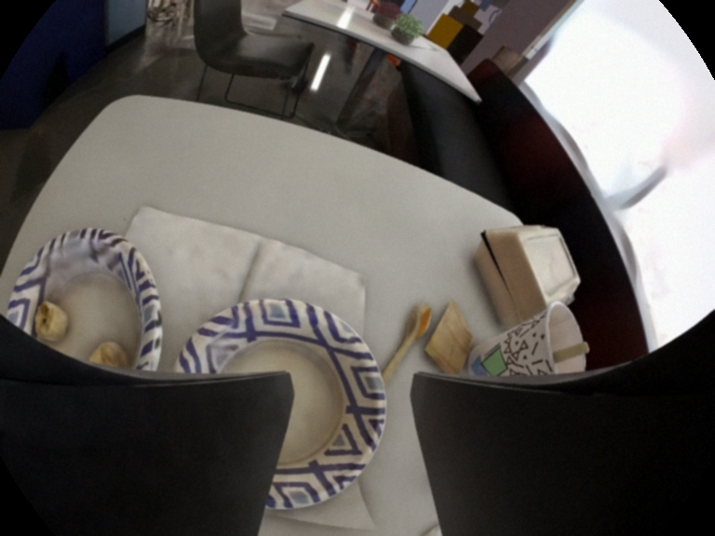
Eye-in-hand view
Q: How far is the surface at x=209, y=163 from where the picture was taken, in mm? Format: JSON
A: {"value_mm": 257}
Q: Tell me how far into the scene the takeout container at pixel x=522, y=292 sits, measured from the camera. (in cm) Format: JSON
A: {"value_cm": 29.5}
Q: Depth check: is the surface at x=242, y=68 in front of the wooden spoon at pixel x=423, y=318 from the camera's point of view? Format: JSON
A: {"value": false}
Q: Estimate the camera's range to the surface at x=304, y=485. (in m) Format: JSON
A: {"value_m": 0.149}
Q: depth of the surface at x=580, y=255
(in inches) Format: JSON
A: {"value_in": 30.8}
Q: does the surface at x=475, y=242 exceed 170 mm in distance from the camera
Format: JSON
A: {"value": true}
